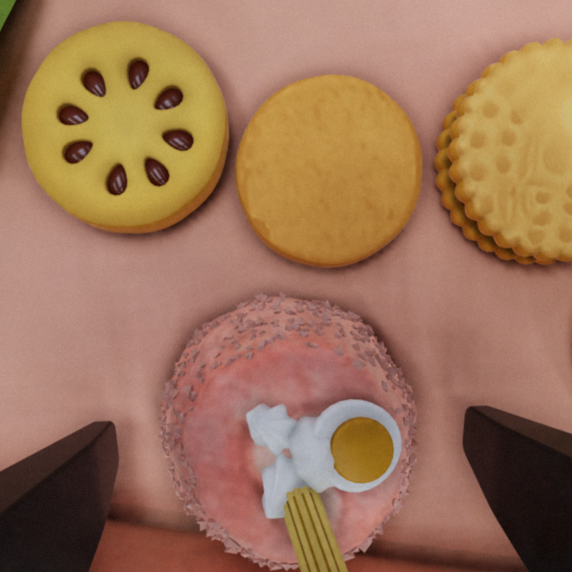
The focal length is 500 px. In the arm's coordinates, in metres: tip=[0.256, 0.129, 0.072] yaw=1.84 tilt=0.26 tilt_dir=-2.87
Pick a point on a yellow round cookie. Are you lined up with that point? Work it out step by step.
Yellow round cookie: at (128, 118)
Going straight down, the gripper lands at: (286, 424)
Offset right in the image ~ -0.032 m
Offset up in the image ~ 0.070 m
Image right, in the arm's axes = (cos(yaw), sin(yaw)) = (cos(1.84), sin(1.84)) = (-0.266, 0.964)
Image up, in the arm's axes = (-sin(yaw), cos(yaw)) = (-0.964, -0.266)
Move = offset right * image right + offset up * image up = -0.032 * (-0.266, 0.964) + 0.070 * (-0.964, -0.266) = (-0.059, -0.049) m
New position = tip + move = (0.256, 0.129) + (-0.059, -0.049) = (0.197, 0.080) m
Length of the move = sqrt((-0.059)**2 + (-0.049)**2) = 0.077 m
Lined up (within 0.02 m)? 0.077 >= 0.02, so no
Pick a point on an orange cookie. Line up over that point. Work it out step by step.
Orange cookie: at (363, 151)
Going straight down, the gripper lands at: (286, 424)
Offset right in the image ~ 0.019 m
Offset up in the image ~ 0.062 m
Image right, in the arm's axes = (cos(yaw), sin(yaw)) = (cos(1.84), sin(1.84)) = (-0.266, 0.964)
Image up, in the arm's axes = (-sin(yaw), cos(yaw)) = (-0.964, -0.266)
Move = offset right * image right + offset up * image up = 0.019 * (-0.266, 0.964) + 0.062 * (-0.964, -0.266) = (-0.065, 0.002) m
New position = tip + move = (0.256, 0.129) + (-0.065, 0.002) = (0.191, 0.131) m
Length of the move = sqrt((-0.065)**2 + 0.002**2) = 0.065 m
Lined up already (within 0.02 m)? 0.065 >= 0.02, so no
